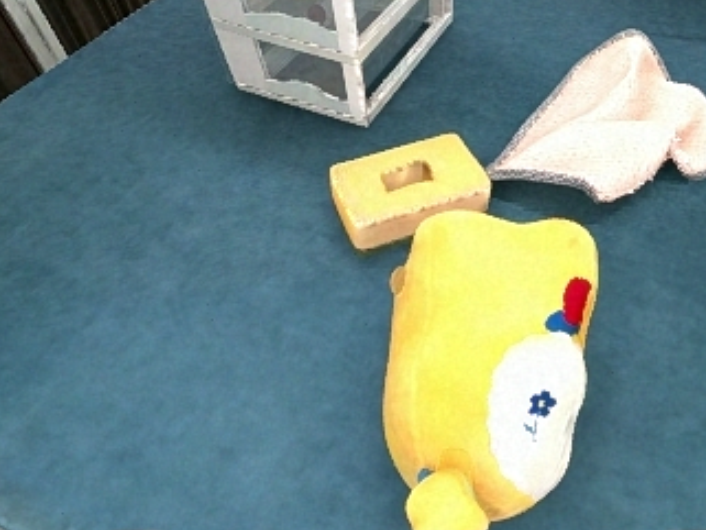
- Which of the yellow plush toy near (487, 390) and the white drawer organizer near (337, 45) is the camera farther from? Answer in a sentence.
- The white drawer organizer is further.
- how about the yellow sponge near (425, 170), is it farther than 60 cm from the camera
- No.
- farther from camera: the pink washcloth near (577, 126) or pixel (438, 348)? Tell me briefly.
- Farther: the pink washcloth near (577, 126)
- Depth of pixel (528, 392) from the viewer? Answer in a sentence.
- Pixel (528, 392) sits about 21.8 cm away.
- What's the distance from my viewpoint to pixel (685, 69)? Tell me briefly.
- Roughly 52.0 cm.
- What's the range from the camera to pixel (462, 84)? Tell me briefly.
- Roughly 53.2 cm from the viewpoint.
